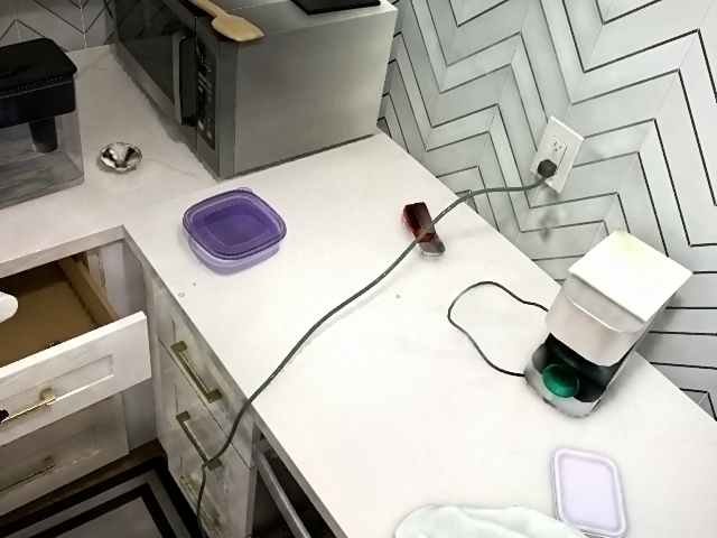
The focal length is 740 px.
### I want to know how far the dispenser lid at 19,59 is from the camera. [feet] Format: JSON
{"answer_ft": 4.3}

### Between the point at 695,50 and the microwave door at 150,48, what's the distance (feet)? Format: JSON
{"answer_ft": 3.6}

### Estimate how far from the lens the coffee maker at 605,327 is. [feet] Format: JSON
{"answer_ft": 3.5}

